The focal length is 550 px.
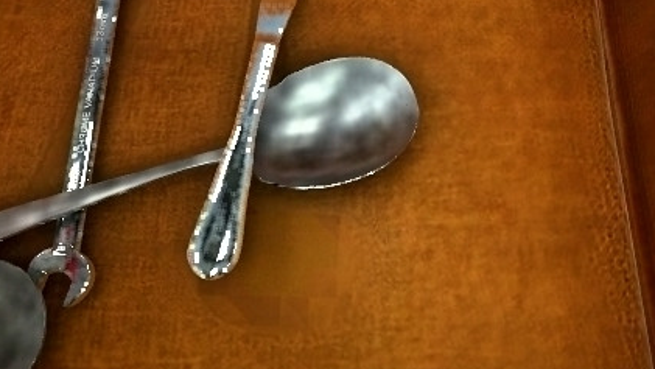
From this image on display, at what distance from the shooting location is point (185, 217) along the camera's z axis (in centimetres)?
26.2

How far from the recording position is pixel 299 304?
244mm

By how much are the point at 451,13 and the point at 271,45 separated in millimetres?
93

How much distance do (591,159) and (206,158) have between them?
181 mm

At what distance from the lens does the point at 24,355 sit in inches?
9.38

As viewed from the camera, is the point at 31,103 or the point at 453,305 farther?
the point at 31,103

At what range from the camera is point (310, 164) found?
0.257 m

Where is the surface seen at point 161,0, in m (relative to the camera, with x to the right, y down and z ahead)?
(-0.083, -0.092, 0.295)

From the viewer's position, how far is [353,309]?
9.49 inches

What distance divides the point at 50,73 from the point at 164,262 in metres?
0.112

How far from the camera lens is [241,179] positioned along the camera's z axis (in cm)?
24.2

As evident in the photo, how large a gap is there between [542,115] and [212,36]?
16.8cm

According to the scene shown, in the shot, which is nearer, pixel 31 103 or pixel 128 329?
pixel 128 329

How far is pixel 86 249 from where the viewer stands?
262mm

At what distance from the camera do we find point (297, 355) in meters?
0.238

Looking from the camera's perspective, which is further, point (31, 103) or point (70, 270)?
point (31, 103)

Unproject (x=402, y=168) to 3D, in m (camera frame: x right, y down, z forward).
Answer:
(0.036, -0.007, 0.258)
